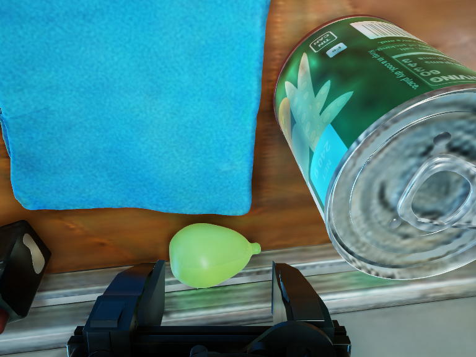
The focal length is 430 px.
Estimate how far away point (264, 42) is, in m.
0.166
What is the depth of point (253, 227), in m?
0.225
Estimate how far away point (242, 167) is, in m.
0.195
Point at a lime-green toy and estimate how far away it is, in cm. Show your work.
Pixel: (202, 242)
Edges: (169, 255), (251, 255)
Size in the image = 251 - 169 = 82 px
Physical size ~ 4.0 cm
Distance = focal length * physical size / size in the image = 430 * 4.0 / 82 = 21.0 cm
